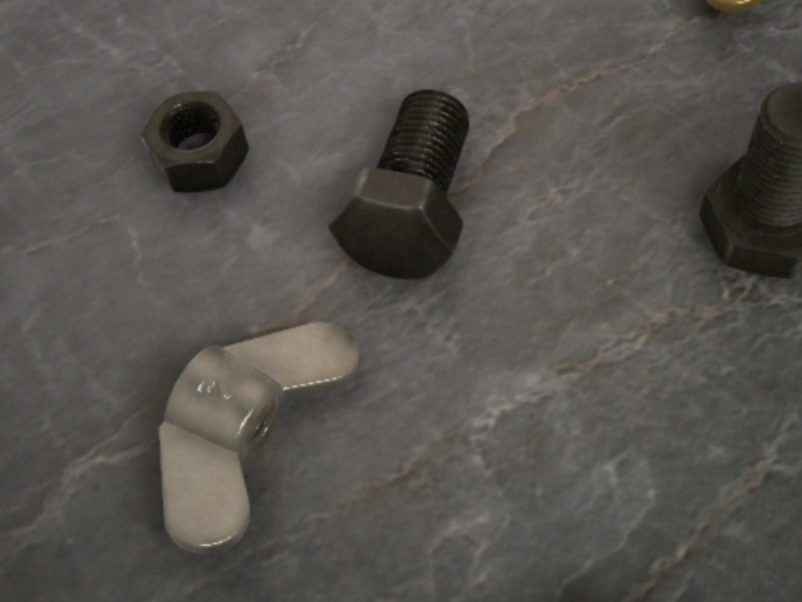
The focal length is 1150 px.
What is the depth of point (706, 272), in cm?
23.9
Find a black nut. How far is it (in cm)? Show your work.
Position in the image: (164, 133)
Edges: (166, 96), (226, 185)
Span in pixels = √((226 − 166)² + (185 − 96)²) = 107 px
Physical span ≈ 2.5 cm
Depth = focal length × physical span ÷ span in pixels = 1150 × 2.5 ÷ 107 = 26.9 cm
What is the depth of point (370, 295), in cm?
24.6
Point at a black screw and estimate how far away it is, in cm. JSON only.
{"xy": [386, 232], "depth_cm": 23.5}
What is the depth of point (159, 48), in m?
0.29
